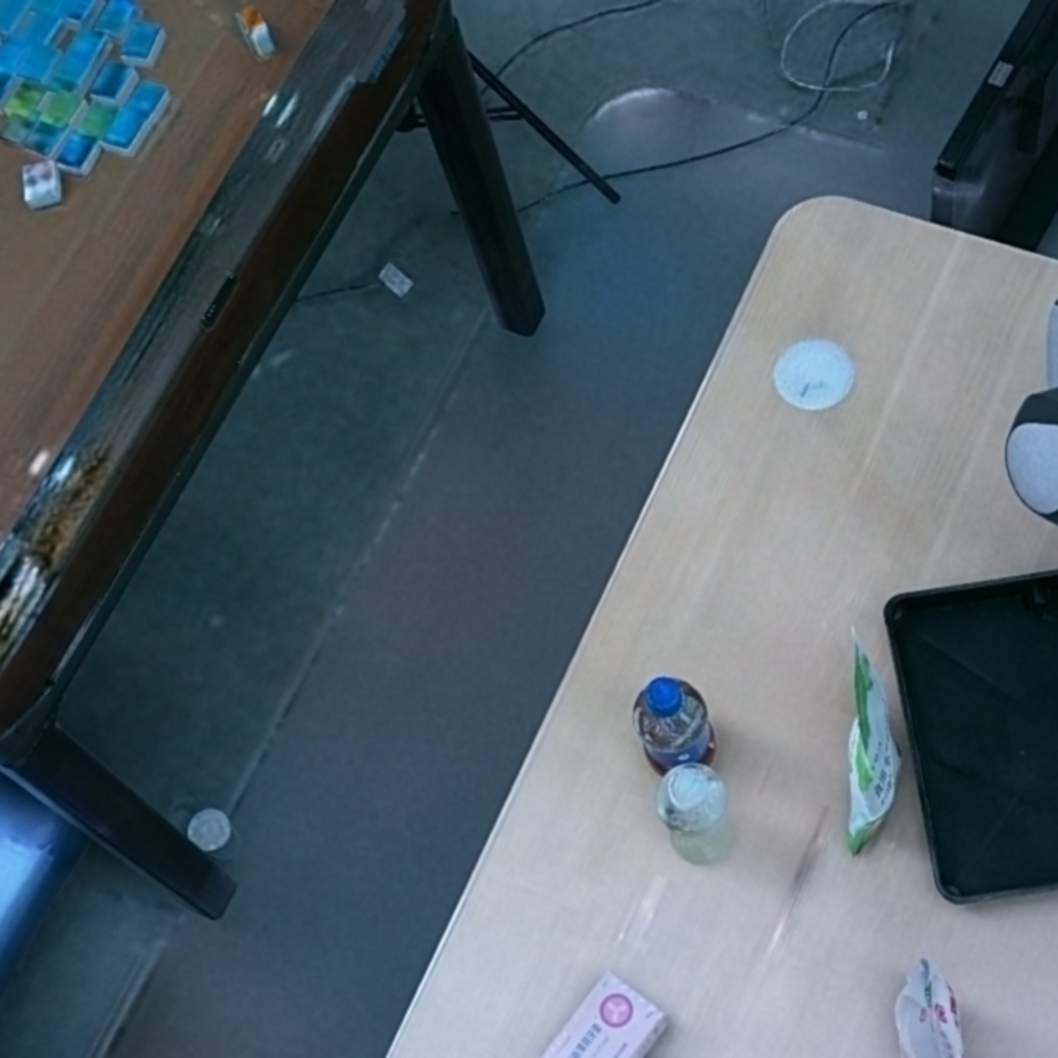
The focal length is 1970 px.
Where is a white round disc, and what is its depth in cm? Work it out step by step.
Position in the image: (816, 366)
Endpoints: (774, 374), (855, 374)
Apparent size = 855 − 774 = 81 px
Physical size ≈ 7.7 cm
Distance from the camera = focal length × physical size / apparent size = 1970 × 7.7 / 81 = 187.3 cm
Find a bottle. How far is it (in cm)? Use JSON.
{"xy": [692, 842], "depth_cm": 162.5}
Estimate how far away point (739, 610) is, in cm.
179.3
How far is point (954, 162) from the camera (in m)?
2.366
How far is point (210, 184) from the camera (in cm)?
202.4
